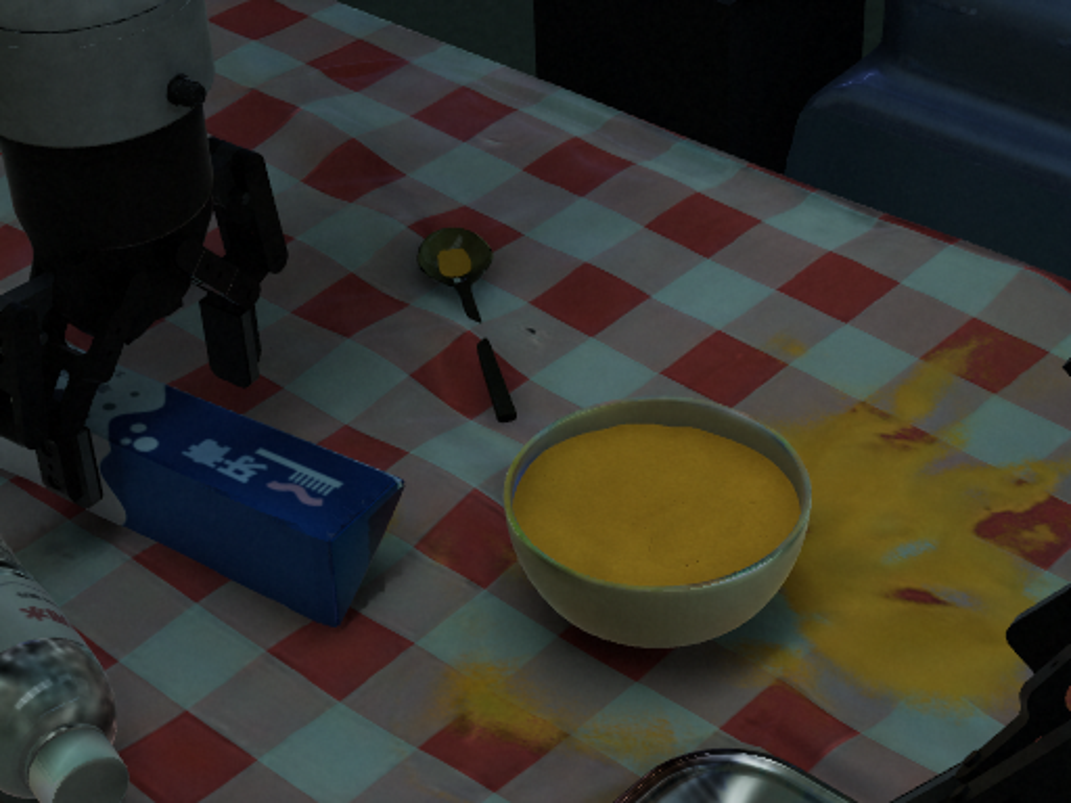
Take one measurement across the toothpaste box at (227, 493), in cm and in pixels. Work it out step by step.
Actual size ~ 6.0 cm
Opposite edges: (200, 562), (257, 422)
Size in the image = sqrt((257 - 200)**2 + (562 - 422)**2) = 151 px
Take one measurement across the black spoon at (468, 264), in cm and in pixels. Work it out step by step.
Actual size ~ 2.8 cm
Opposite edges: (447, 286), (489, 244)
Size in the image = sqrt((489 - 447)**2 + (286 - 244)**2) = 59 px
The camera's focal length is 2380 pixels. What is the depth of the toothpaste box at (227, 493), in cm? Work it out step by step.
Distance = focal length * actual size / size in the image = 2380 * 6.0 / 151 = 94.6 cm
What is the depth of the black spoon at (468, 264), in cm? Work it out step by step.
Distance = focal length * actual size / size in the image = 2380 * 2.8 / 59 = 112.9 cm
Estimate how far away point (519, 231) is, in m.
1.124
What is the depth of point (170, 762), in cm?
85.5
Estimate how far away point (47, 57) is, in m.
0.809
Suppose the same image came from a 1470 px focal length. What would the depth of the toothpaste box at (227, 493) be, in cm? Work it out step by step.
Distance = focal length * actual size / size in the image = 1470 * 6.0 / 151 = 58.4 cm
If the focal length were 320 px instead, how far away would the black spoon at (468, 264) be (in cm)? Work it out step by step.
Distance = focal length * actual size / size in the image = 320 * 2.8 / 59 = 15.2 cm
